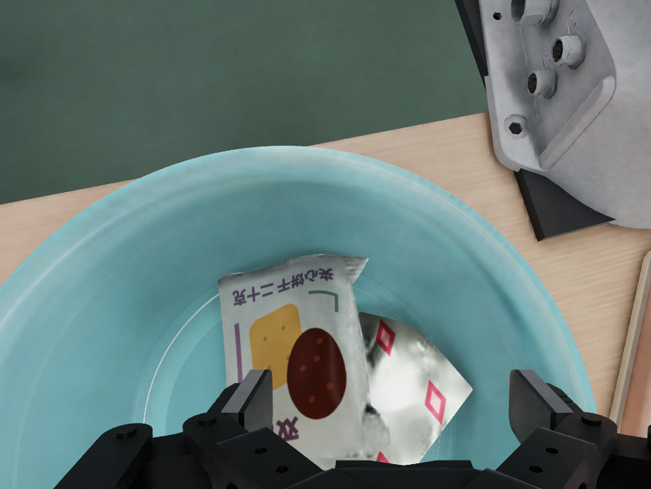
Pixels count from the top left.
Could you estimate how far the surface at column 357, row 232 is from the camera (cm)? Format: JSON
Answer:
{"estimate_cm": 22.7}
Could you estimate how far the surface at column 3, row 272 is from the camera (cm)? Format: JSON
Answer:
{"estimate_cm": 28.0}
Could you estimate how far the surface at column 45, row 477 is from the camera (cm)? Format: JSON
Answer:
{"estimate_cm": 20.3}
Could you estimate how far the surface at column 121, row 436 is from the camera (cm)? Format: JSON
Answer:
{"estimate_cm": 11.8}
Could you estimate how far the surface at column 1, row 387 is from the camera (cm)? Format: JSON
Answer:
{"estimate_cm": 18.6}
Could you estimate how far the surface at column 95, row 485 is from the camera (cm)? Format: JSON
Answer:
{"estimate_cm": 9.9}
